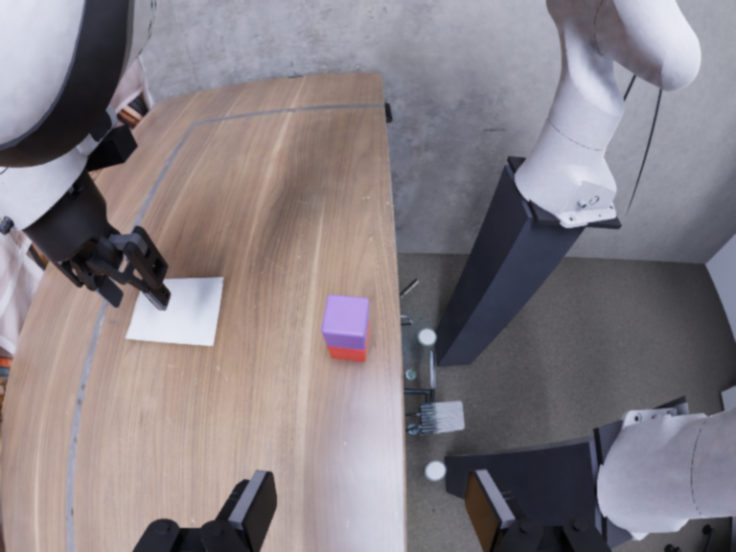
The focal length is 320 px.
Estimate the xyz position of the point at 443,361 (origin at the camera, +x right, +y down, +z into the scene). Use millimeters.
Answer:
(286, 326, 1164)

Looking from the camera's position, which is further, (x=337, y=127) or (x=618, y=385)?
(x=618, y=385)

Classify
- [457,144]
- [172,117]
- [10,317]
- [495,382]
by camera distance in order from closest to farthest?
[10,317] → [172,117] → [457,144] → [495,382]

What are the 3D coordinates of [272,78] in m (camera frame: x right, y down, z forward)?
(-0.282, -0.585, 0.791)

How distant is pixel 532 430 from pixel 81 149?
1.442m

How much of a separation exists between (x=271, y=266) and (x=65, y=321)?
1.343 ft

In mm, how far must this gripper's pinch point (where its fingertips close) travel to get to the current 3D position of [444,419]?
736

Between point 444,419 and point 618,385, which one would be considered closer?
point 444,419

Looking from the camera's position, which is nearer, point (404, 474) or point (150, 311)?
point (404, 474)

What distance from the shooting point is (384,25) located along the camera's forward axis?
664 mm

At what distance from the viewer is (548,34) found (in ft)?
2.029

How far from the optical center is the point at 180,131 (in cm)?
65.5

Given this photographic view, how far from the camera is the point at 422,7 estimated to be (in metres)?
0.613

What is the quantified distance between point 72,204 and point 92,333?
339mm

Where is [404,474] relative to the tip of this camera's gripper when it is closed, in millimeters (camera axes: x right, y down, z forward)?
(38, 117, 169)

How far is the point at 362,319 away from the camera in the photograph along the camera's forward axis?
0.979 ft

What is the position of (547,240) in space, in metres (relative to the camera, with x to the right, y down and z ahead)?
(0.339, -0.068, 0.536)

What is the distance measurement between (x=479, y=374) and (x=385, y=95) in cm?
107.7

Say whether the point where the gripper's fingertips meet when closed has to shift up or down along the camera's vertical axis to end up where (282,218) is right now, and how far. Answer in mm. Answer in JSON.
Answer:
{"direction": "up", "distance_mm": 182}

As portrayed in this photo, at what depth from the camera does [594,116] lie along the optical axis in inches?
12.85

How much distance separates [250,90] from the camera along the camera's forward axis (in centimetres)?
75.2

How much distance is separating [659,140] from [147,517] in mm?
1764

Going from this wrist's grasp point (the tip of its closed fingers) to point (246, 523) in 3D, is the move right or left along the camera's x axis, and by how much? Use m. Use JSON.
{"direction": "left", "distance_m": 0.043}

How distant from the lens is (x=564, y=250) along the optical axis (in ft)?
1.850

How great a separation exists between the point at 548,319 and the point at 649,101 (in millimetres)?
1045

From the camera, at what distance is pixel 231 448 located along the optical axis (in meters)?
0.302

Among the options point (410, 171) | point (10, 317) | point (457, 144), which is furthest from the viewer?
point (410, 171)
